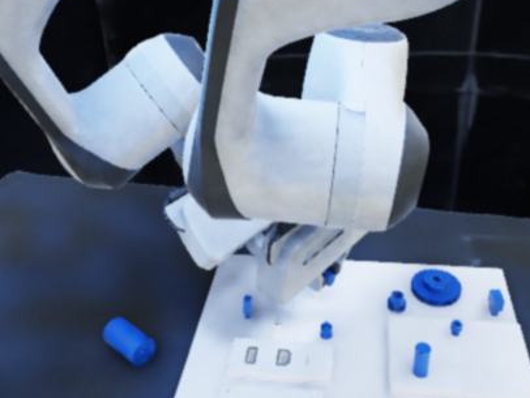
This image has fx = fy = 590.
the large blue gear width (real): 63 mm.
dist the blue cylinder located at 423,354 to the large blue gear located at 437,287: 142 mm.
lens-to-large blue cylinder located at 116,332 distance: 692 mm.
